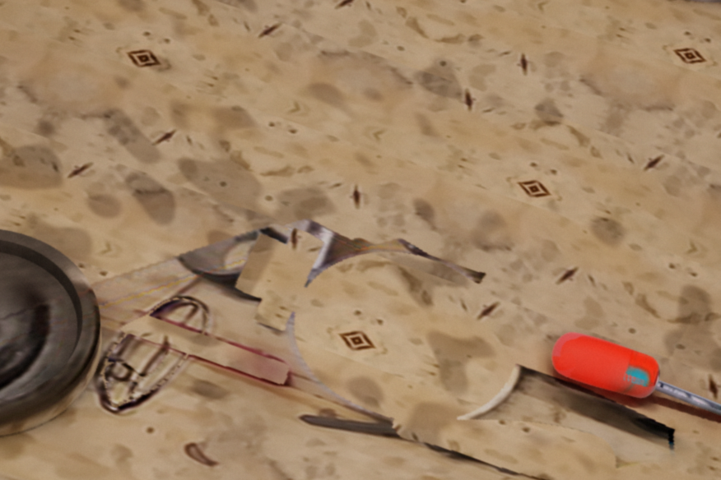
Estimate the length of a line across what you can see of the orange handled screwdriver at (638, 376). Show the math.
True size ≈ 2.2 cm
Opposite edges: (632, 396), (646, 354)
Apparent size = sqrt((646 - 632)^2 + (396 - 354)^2) = 44 px
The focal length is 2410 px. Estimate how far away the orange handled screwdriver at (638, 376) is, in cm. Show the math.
Depth = focal length * true size / apparent size = 2410 * 2.2 / 44 = 120.5 cm
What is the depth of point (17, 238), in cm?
122.1
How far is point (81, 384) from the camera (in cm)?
117.6
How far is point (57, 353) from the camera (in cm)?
118.2
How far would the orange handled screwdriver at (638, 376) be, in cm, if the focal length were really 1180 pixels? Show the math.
Depth = focal length * true size / apparent size = 1180 * 2.2 / 44 = 59.0 cm
